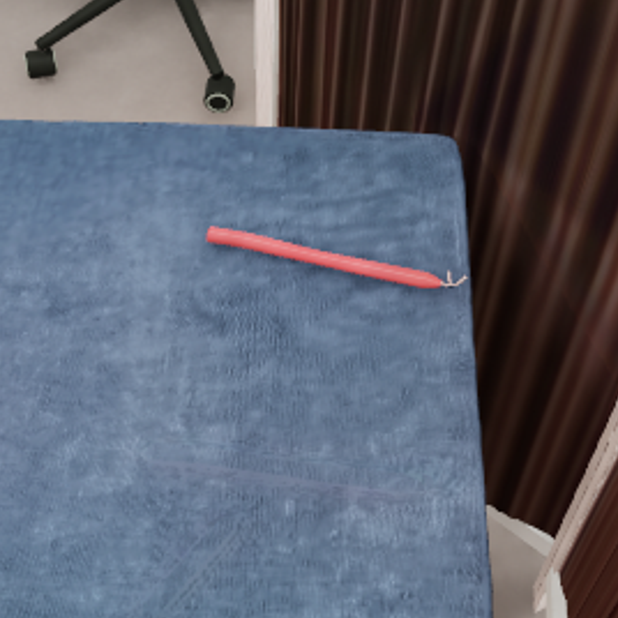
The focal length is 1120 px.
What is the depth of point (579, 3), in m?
0.862
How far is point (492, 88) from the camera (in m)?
0.973
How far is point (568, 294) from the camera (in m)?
1.083
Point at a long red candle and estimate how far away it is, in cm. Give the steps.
Location: (261, 245)
Edge pixels: (207, 234), (458, 285)
Apparent span = sqrt((458 - 207)^2 + (285 - 234)^2) = 256 px
Real span ≈ 20.9 cm
Distance from the camera = focal length * real span / apparent span = 1120 * 20.9 / 256 = 91.4 cm
